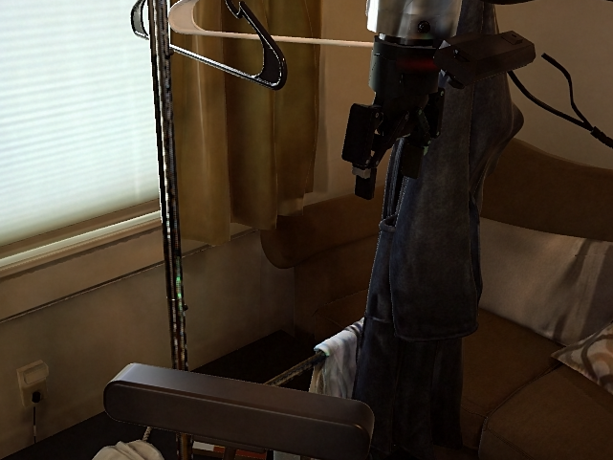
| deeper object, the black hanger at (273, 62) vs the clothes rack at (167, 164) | the clothes rack |
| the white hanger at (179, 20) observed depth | 992 millimeters |
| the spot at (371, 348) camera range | 1168 millimeters |
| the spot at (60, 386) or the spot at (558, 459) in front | the spot at (558, 459) |
